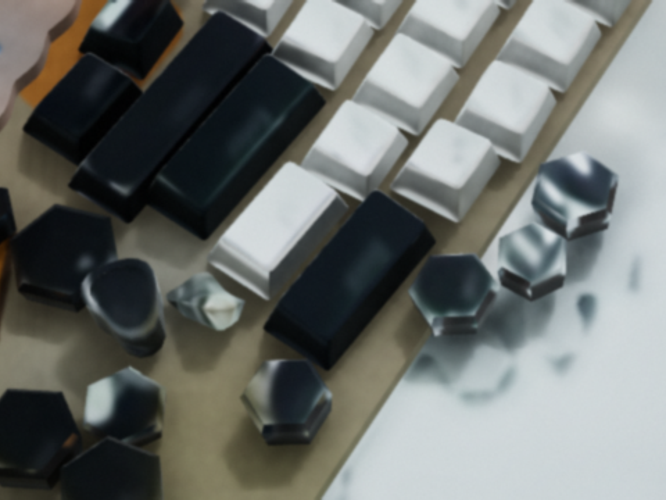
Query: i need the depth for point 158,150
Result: 20.2 inches
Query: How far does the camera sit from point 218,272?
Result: 20.0 inches
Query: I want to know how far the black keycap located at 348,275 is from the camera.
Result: 19.4 inches
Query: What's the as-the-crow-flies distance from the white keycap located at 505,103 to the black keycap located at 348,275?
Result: 1.9 inches
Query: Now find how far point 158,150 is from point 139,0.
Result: 1.4 inches
